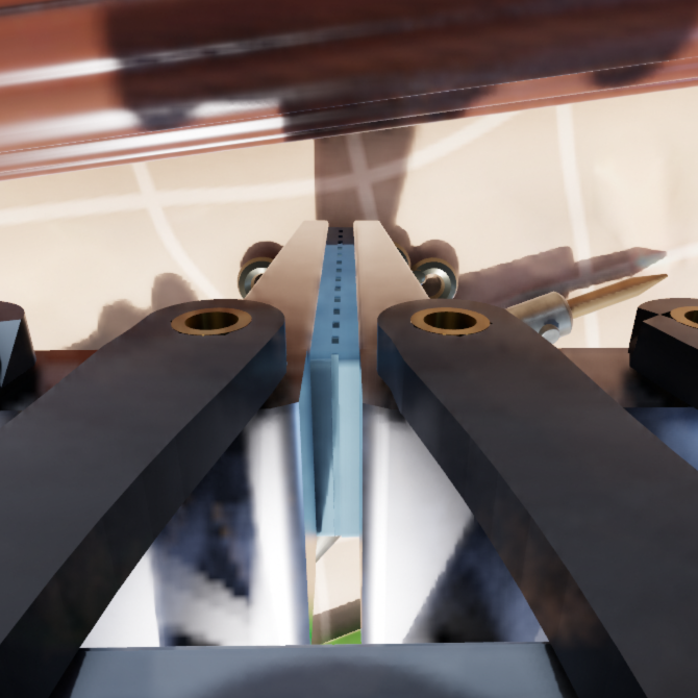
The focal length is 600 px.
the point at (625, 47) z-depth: 7.7 cm
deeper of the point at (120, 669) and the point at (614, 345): the point at (614, 345)
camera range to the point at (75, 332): 13.1 cm
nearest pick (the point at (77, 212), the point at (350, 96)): the point at (350, 96)
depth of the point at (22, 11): 7.4 cm
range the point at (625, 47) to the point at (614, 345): 7.3 cm
